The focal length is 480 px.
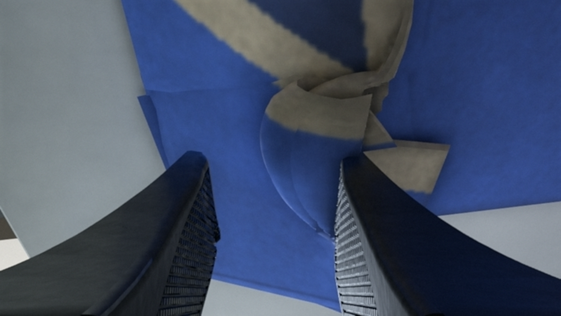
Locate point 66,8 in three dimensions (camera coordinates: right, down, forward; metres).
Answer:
(-0.056, -0.039, 0.124)

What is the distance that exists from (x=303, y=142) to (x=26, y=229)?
0.393 feet

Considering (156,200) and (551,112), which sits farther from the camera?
(551,112)

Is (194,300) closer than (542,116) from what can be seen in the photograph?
Yes

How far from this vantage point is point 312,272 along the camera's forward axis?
149mm

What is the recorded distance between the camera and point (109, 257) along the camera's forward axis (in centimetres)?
6.6

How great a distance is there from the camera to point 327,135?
10.6 centimetres

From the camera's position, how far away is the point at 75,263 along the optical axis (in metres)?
0.064

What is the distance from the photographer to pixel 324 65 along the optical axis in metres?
0.112

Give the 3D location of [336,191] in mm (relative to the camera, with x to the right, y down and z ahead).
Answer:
(13, 8, 114)

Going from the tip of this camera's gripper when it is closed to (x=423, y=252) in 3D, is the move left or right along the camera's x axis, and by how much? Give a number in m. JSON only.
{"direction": "right", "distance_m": 0.022}

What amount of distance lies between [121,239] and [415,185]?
0.117m

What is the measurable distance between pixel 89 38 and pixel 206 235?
0.067 meters

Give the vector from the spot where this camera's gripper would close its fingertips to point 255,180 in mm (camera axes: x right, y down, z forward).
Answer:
(-6, 1, 20)

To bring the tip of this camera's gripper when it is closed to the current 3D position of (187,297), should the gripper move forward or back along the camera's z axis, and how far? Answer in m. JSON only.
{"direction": "back", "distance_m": 0.032}

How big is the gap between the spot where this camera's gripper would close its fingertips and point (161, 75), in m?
0.043

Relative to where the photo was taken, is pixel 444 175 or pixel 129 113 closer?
pixel 129 113

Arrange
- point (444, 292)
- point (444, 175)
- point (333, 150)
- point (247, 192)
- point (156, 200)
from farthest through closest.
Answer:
point (444, 175) > point (247, 192) > point (333, 150) > point (156, 200) > point (444, 292)

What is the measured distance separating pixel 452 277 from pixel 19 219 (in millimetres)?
159

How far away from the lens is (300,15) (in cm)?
10.6

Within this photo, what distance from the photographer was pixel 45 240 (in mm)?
177

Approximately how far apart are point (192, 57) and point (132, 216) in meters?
0.056

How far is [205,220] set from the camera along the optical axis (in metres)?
0.102

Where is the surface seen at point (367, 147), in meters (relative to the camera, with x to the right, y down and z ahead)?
(0.021, -0.003, 0.112)

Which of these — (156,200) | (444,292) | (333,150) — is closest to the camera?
(444,292)

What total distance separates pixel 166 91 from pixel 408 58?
71mm

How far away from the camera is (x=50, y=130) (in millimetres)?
147
